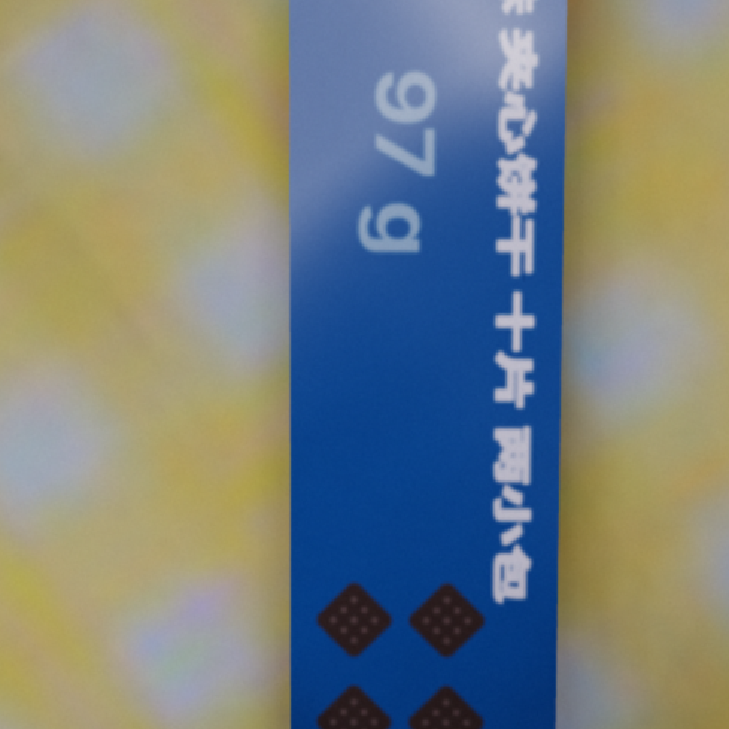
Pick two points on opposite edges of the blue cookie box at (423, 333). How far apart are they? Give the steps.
Real size ≈ 4.6 cm
Opposite edges: (290, 333), (561, 333)
Size in pixels = 561 - 290 = 271 px
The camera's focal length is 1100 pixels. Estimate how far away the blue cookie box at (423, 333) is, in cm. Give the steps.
Depth = focal length * real size / size in pixels = 1100 * 4.6 / 271 = 18.7 cm
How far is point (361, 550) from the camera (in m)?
0.19
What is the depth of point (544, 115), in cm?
18.3
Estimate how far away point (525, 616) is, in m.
0.19
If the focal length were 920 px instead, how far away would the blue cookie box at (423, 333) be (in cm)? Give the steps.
Depth = focal length * real size / size in pixels = 920 * 4.6 / 271 = 15.6 cm
